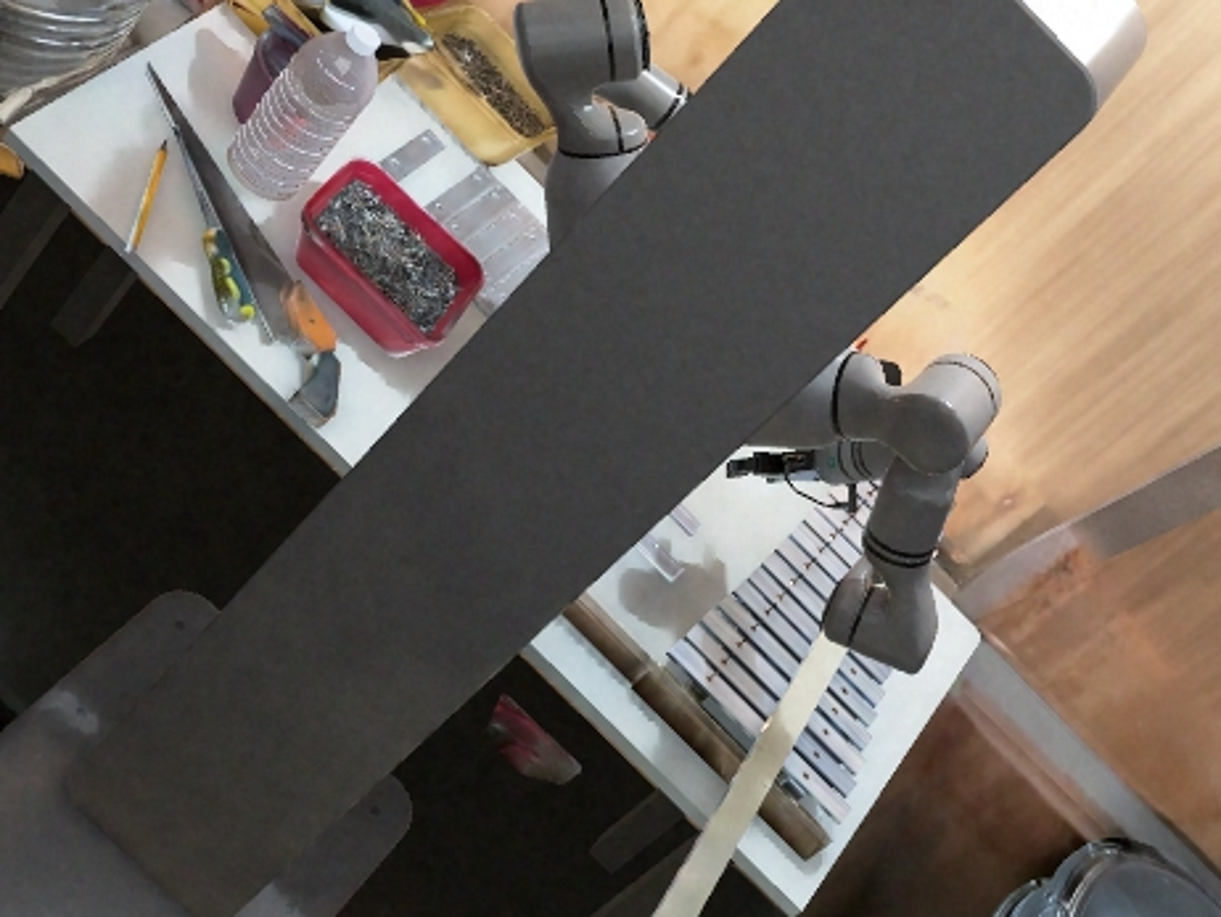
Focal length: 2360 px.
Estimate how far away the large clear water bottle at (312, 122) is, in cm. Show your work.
Physical size ≈ 8.8 cm
Endpoints: (269, 89), (337, 142)
Size in pixels = √((337 − 269)² + (142 − 89)²) = 86 px
Depth = focal length × physical size ÷ size in pixels = 2360 × 8.8 ÷ 86 = 241.5 cm
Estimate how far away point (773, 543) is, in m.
2.799
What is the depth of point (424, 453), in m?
2.070
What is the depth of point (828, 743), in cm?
259.2
